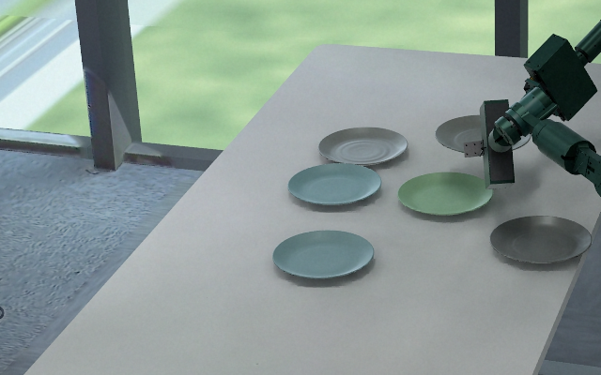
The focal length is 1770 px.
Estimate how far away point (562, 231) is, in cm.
323.3
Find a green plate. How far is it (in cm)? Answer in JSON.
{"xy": [442, 198], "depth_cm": 338.6}
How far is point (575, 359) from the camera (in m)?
4.282
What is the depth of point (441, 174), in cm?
345.4
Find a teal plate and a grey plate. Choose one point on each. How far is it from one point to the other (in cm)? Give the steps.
Teal plate: pixel (349, 185), depth ≈ 345.8 cm
Grey plate: pixel (531, 232), depth ≈ 323.4 cm
Offset in the image plane ≈ 33.8 cm
Depth offset = 345.8 − 323.4 = 22.4 cm
Total distance = √(offset in the image plane² + depth offset²) = √(33.8² + 22.4²) = 40.5 cm
